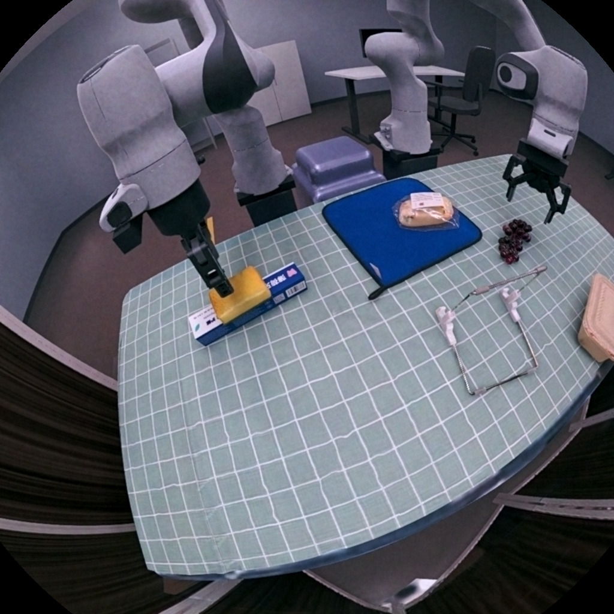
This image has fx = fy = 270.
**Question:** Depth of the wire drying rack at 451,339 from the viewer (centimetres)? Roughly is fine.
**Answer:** about 38 cm

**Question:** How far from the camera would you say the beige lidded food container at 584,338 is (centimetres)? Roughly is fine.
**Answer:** about 29 cm

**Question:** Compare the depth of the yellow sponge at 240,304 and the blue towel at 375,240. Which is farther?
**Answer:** the blue towel

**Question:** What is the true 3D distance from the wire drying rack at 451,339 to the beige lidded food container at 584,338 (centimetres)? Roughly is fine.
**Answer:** about 29 cm

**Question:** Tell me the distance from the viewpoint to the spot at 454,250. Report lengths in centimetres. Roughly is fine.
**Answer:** about 48 cm

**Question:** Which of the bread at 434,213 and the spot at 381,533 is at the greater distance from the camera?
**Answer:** the bread at 434,213

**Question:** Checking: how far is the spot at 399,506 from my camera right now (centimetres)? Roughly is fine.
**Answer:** about 27 cm

